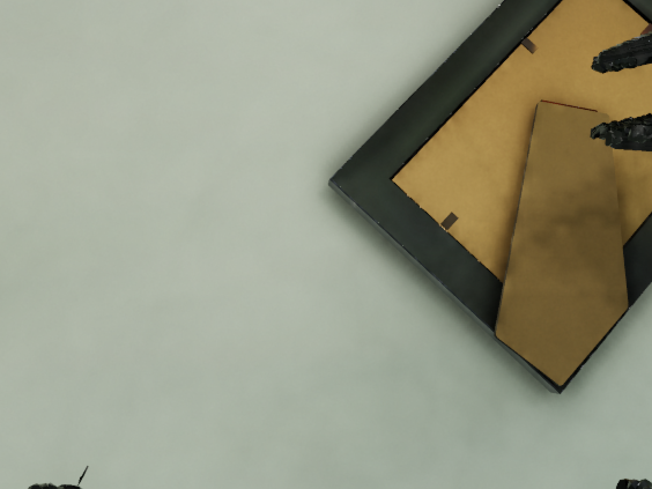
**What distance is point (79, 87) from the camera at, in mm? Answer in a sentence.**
The distance from the camera to point (79, 87) is 317 millimetres.

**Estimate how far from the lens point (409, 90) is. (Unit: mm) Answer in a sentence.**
Seen from the camera, point (409, 90) lies at a depth of 328 millimetres.

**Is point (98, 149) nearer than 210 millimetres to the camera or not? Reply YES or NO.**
NO.

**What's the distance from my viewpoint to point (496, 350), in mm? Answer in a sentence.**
Along the camera's viewing axis, point (496, 350) is 312 millimetres out.

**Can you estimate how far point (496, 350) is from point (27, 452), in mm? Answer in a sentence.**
Measured in 3D, the distance from point (27, 452) to point (496, 350) is 213 millimetres.

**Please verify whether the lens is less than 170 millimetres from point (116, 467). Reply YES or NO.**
NO.

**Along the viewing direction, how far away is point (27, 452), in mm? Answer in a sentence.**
The depth of point (27, 452) is 293 millimetres.

